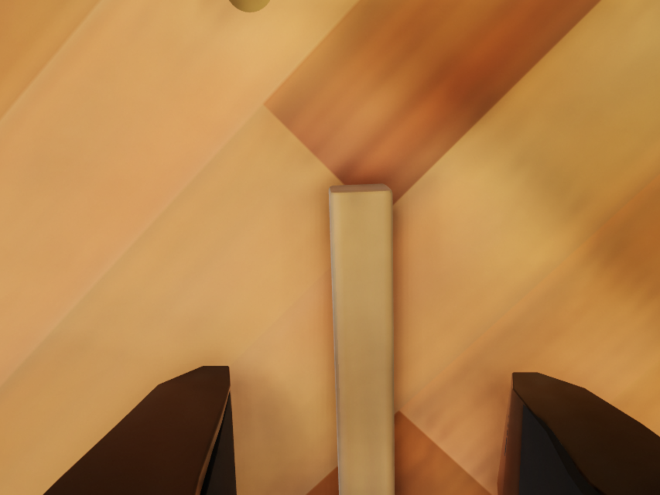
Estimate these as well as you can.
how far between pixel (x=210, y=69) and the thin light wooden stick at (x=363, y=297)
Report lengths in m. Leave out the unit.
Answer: 0.047
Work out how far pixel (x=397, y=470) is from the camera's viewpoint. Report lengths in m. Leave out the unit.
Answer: 0.110
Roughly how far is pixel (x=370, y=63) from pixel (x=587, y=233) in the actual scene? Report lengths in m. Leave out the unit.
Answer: 0.051
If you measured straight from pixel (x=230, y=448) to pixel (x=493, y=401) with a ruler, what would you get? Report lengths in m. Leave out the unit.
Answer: 0.057
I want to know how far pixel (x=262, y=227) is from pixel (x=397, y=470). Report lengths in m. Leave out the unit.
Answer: 0.057
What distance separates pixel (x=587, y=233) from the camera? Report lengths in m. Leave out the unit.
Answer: 0.100
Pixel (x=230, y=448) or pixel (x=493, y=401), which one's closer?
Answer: pixel (x=230, y=448)
